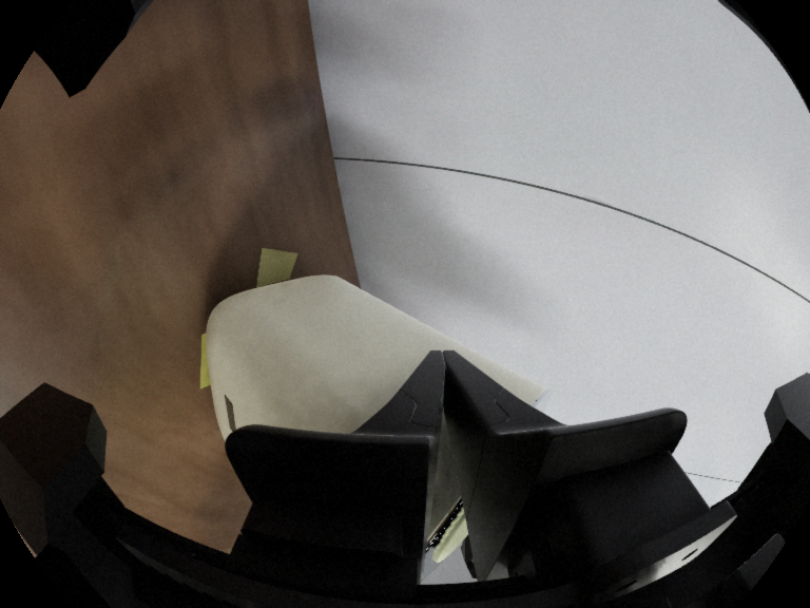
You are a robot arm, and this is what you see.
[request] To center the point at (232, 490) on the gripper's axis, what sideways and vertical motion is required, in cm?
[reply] 18.1 to the left, 19.0 down
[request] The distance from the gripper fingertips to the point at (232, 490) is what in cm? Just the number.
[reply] 26.8
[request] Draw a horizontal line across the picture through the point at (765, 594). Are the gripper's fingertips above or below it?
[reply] Above.
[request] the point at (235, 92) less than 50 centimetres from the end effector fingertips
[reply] Yes.
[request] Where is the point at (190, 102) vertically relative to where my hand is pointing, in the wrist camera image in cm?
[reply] 12.2 up
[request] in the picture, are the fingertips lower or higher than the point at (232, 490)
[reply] Higher.
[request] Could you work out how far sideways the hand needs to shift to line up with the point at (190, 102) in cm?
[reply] 13.3 to the left
